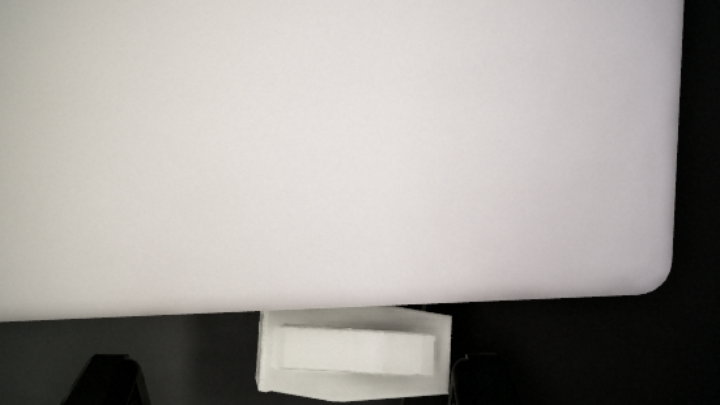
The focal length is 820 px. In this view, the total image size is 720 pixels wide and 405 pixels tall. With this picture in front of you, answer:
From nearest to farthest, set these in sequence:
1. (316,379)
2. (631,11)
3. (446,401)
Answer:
(631,11)
(316,379)
(446,401)

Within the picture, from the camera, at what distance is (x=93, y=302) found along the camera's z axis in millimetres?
96

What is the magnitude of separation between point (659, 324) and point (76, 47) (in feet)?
0.282

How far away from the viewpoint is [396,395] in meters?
0.101

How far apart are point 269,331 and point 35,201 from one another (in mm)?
31

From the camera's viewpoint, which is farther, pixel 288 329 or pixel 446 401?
pixel 446 401

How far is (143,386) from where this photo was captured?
106mm

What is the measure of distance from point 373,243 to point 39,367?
7.5 cm

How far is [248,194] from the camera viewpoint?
0.295 feet

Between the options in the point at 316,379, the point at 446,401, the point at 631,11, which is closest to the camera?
the point at 631,11

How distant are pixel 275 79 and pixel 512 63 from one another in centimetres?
2.4

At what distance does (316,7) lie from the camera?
82mm

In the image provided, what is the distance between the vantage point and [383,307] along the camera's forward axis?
0.103 meters

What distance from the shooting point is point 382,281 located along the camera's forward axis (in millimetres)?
92

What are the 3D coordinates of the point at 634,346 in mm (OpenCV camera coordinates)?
(40, 21, 119)

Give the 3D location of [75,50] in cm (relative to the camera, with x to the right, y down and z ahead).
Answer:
(-3.0, -1.6, 8.6)

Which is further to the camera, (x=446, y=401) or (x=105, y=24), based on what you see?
(x=446, y=401)

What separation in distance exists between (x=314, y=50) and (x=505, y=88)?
0.020 meters

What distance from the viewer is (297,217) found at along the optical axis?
9.0 centimetres

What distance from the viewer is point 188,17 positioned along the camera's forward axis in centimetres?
8.4

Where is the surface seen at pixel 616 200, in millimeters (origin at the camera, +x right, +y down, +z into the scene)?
(27, 0, 87)

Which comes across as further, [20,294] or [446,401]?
[446,401]
